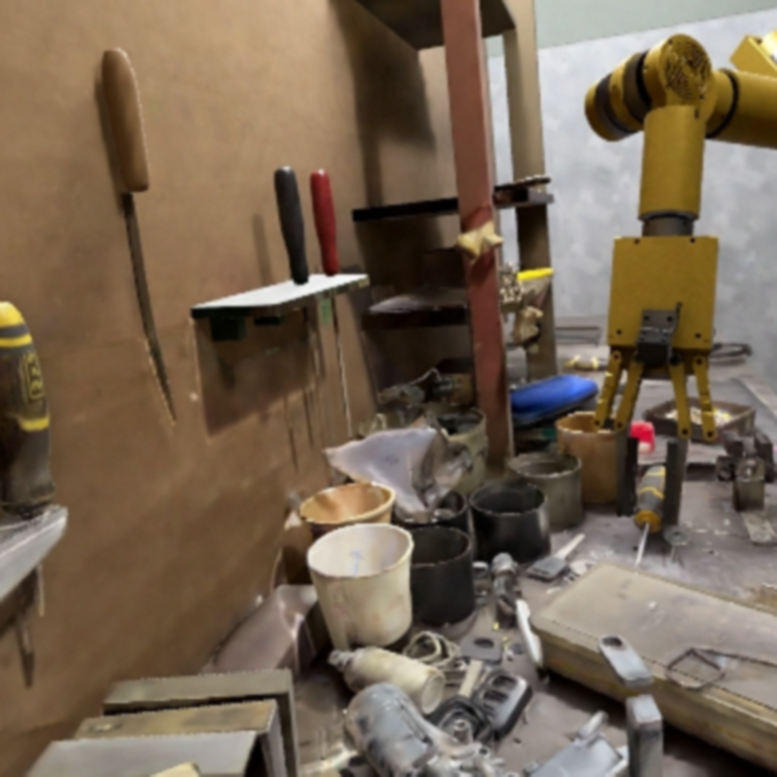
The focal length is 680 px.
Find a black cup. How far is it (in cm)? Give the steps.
Location: (522, 524)
Opposite edges: (473, 529), (548, 520)
Size in the image = √((548 - 473)² + (529 - 520)²) = 76 px
Physical size ≈ 6.4 cm
Distance from the camera = focal length × physical size / size in the image = 680 × 6.4 / 76 = 57.3 cm
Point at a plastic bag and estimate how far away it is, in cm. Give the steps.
Location: (421, 471)
Opposite edges: (377, 483), (435, 416)
Size in the image = √((435 - 377)² + (483 - 416)²) = 89 px
Physical size ≈ 7.6 cm
Distance from the camera = focal length × physical size / size in the image = 680 × 7.6 / 89 = 58.1 cm
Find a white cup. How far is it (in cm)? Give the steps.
Location: (366, 617)
Opposite edges: (314, 587), (409, 589)
Size in the image = √((409 - 314)² + (589 - 587)²) = 95 px
Physical size ≈ 6.3 cm
Distance from the camera = focal length × physical size / size in the image = 680 × 6.3 / 95 = 45.1 cm
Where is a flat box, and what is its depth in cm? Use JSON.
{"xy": [645, 609], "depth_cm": 43.3}
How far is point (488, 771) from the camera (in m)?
0.297
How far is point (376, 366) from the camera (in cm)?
83.1
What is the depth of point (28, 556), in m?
0.307
